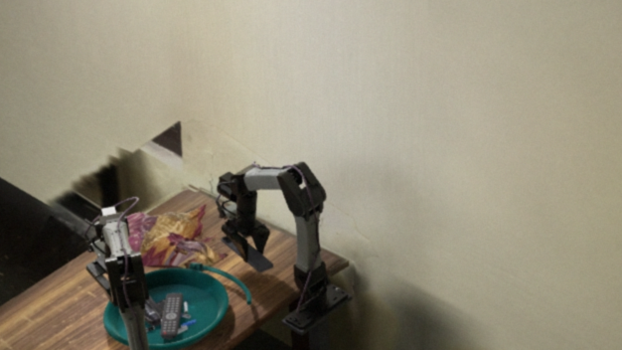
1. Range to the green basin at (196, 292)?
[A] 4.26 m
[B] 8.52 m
[A] 4.26 m
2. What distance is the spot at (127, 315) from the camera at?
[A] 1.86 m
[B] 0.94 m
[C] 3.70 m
[C] 3.70 m
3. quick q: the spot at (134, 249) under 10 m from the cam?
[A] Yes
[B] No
[A] Yes
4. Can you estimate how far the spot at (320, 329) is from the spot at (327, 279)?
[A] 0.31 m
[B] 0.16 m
[B] 0.16 m
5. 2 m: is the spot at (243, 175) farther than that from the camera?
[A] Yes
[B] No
[A] Yes
